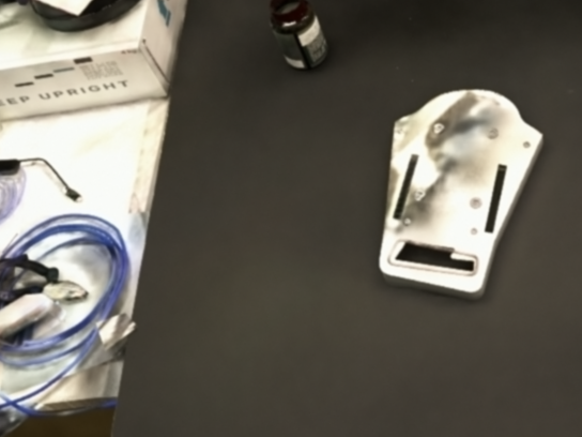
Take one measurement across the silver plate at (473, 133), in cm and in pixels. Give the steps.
Physical size ≈ 15.8 cm
Opposite edges: (389, 180), (517, 202)
Size in pixels = √((517 − 389)² + (202 − 180)²) = 130 px
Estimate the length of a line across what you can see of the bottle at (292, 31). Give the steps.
Physical size ≈ 6.2 cm
Opposite edges: (277, 39), (317, 21)
Size in pixels = √((317 − 277)² + (39 − 21)²) = 44 px
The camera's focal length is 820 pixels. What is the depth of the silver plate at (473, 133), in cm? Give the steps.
Depth = focal length × physical size / size in pixels = 820 × 15.8 / 130 = 99.7 cm
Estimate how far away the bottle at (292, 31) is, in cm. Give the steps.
Depth = focal length × physical size / size in pixels = 820 × 6.2 / 44 = 115.5 cm
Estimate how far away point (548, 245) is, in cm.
94.2
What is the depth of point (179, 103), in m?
1.218
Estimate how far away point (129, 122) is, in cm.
125.5
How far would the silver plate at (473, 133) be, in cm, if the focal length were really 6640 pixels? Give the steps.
Depth = focal length × physical size / size in pixels = 6640 × 15.8 / 130 = 807.0 cm
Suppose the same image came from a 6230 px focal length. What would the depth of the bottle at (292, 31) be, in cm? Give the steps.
Depth = focal length × physical size / size in pixels = 6230 × 6.2 / 44 = 877.9 cm
